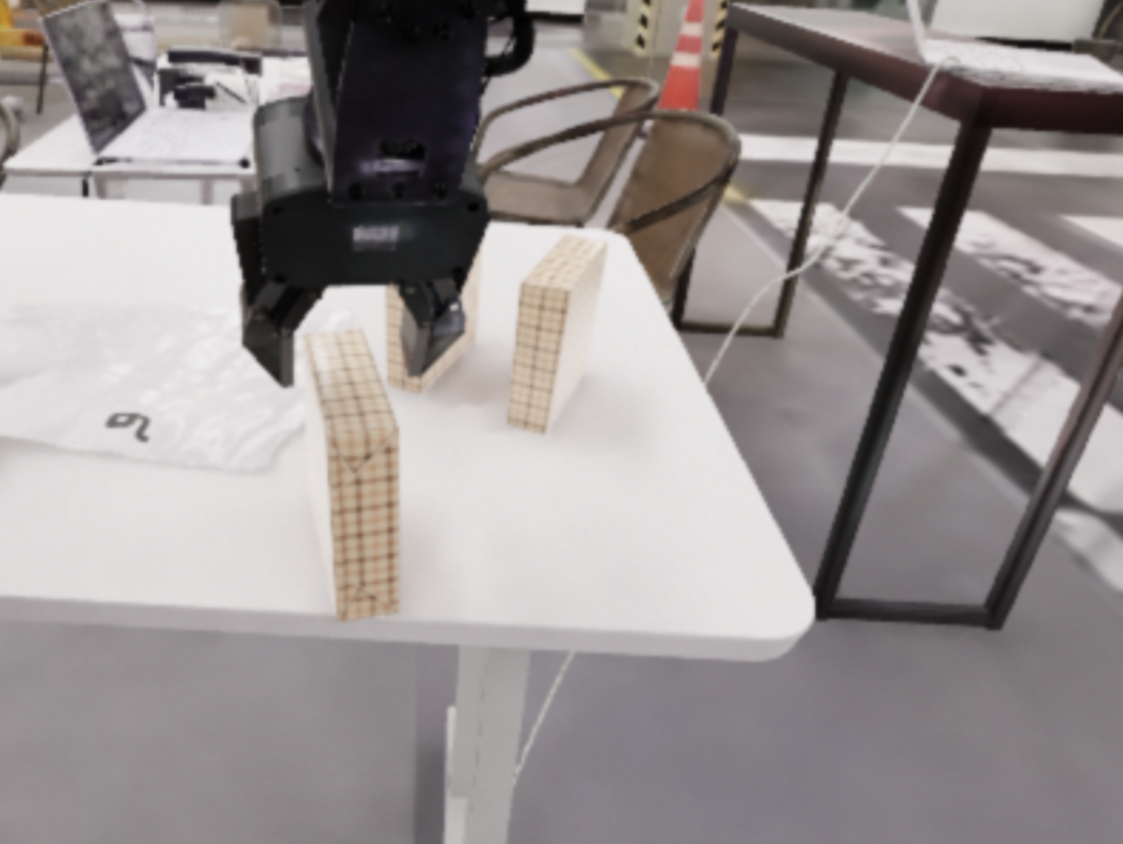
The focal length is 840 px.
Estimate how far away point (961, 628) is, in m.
1.50
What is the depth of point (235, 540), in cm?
43.2
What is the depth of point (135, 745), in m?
1.20
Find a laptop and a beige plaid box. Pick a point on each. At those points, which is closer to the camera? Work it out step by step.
Laptop: at (109, 106), depth ~ 153.3 cm
Beige plaid box: at (352, 500), depth ~ 35.7 cm
Compare the depths: 35.7 < 153.3
Answer: beige plaid box
